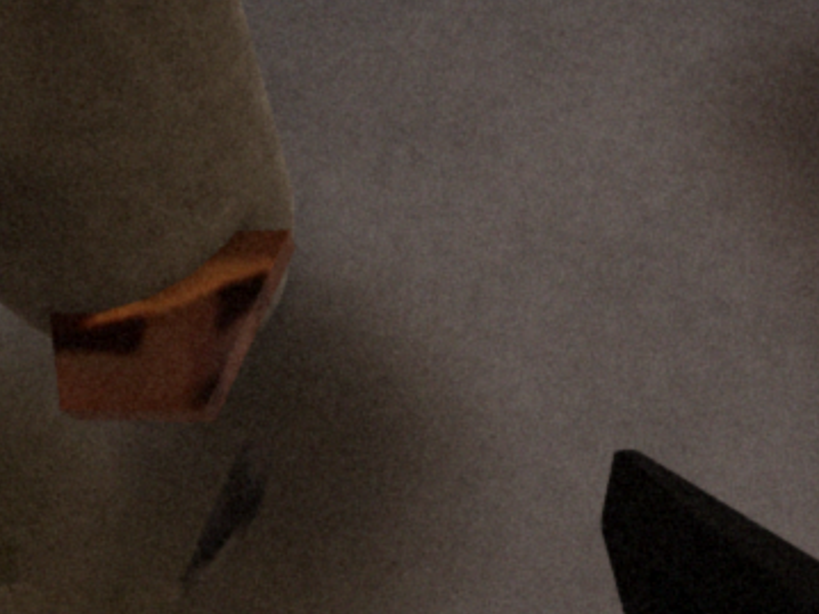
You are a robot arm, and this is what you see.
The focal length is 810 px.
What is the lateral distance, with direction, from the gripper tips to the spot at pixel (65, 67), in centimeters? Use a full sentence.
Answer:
Laterally, the spot at pixel (65, 67) lies away from the gripper tips by 9.4 centimetres to the left.
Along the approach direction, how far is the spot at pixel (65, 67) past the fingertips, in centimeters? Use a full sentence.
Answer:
In the pointing direction, the distance still to close between the jaws and the spot at pixel (65, 67) is 24.6 centimetres.
